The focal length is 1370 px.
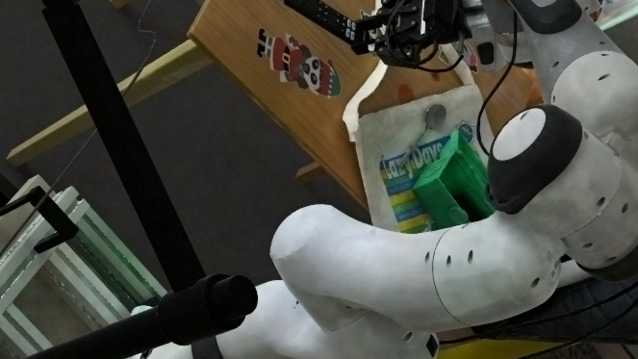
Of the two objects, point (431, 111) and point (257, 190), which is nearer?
point (431, 111)

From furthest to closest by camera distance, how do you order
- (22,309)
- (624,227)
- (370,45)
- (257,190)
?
(257,190)
(370,45)
(22,309)
(624,227)

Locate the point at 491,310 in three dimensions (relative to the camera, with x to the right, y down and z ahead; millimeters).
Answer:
(178, 136, 1410)

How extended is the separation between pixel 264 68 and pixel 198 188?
614mm

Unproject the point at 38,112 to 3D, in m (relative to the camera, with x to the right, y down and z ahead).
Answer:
(-0.464, -0.111, 2.268)

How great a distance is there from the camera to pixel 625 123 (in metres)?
1.414

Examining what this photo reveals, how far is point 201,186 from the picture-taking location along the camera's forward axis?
2.477m

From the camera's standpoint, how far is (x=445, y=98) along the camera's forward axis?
2155mm

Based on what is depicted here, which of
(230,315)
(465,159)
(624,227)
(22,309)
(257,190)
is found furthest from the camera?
(257,190)

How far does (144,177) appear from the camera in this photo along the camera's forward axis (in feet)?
3.507

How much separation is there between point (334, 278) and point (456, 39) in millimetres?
483

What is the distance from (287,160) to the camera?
2.659m

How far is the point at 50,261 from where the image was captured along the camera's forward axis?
69.40 inches

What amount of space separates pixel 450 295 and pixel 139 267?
1.902 ft

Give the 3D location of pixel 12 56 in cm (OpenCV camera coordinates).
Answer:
(-50.6, -20.3, 226.6)

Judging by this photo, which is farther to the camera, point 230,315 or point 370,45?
point 370,45

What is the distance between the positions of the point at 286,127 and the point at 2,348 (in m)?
0.488

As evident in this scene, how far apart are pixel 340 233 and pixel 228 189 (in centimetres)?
99.4

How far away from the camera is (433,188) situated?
2.011 metres

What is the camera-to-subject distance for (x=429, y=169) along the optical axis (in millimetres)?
2053

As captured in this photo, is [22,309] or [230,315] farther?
[22,309]

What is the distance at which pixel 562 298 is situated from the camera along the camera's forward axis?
2.367m

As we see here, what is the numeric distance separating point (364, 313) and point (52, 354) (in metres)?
0.466
